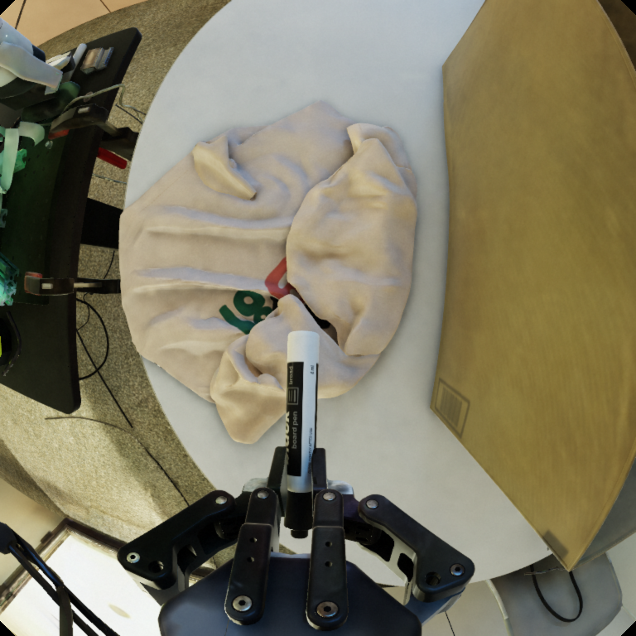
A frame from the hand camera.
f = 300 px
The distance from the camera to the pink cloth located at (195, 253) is 31.4 cm.
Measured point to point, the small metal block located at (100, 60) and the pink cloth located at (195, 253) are 38.1 cm apart.
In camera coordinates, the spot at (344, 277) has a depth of 29.6 cm.
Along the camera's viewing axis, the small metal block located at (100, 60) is 25.4 cm out.
